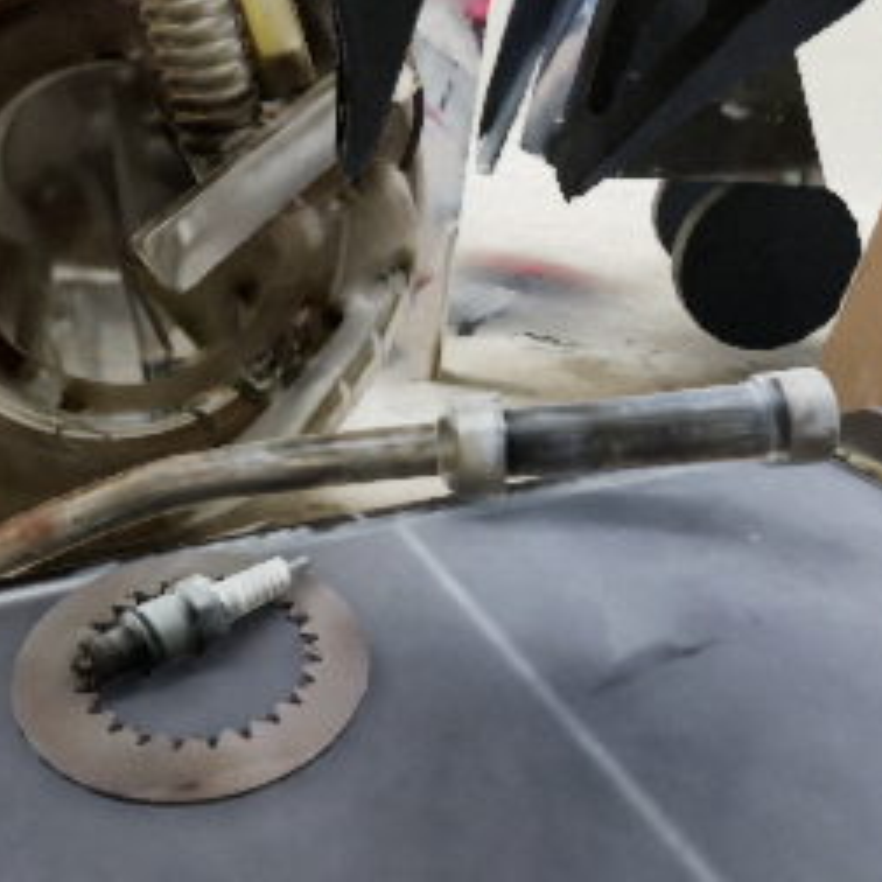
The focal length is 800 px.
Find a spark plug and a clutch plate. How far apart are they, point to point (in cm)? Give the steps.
Spark plug: at (169, 617), depth ≈ 22.1 cm
Clutch plate: at (313, 708), depth ≈ 21.7 cm
Offset in the image plane ≈ 4.7 cm
Depth offset = 22.1 − 21.7 = 0.4 cm
Total distance = √(offset in the image plane² + depth offset²) = √(4.7² + 0.4²) = 4.7 cm
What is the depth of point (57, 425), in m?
0.491
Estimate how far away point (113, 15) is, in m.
0.453
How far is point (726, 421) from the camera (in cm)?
30.5
